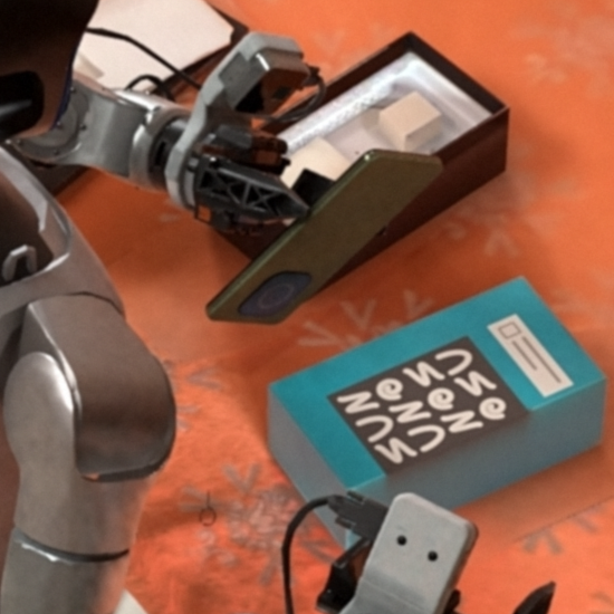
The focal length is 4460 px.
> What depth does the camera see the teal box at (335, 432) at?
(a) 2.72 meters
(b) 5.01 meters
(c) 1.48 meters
a
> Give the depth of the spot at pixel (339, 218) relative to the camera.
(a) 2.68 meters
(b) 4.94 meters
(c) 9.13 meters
a
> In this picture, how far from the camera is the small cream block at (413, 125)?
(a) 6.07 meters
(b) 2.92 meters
b
